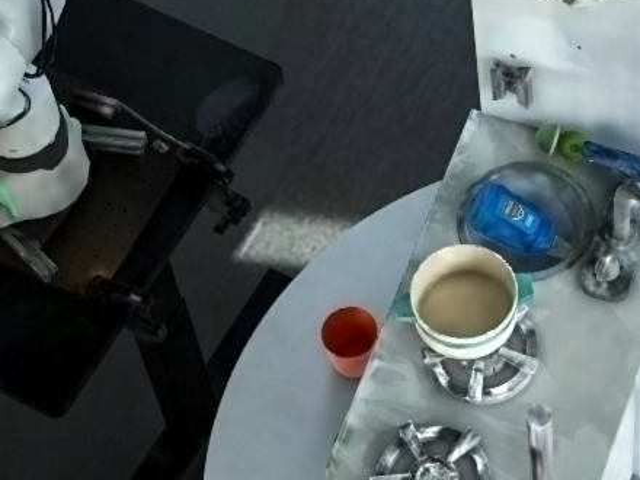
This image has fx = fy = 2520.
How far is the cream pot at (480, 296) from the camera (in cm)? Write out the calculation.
Real span ≈ 13.2 cm
Edge pixels: (429, 345), (499, 256)
Span in pixels = √((499 - 429)² + (345 - 256)²) = 113 px
Depth = focal length · real span / span in pixels = 2520 · 13.2 / 113 = 294.4 cm
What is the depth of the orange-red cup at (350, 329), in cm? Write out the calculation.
Real span ≈ 8.4 cm
Edge pixels: (336, 366), (359, 308)
Span in pixels = √((359 - 336)² + (366 - 308)²) = 62 px
Depth = focal length · real span / span in pixels = 2520 · 8.4 / 62 = 341.4 cm
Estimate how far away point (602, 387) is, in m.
2.904
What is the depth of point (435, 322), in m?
2.929
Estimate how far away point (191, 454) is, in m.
4.046
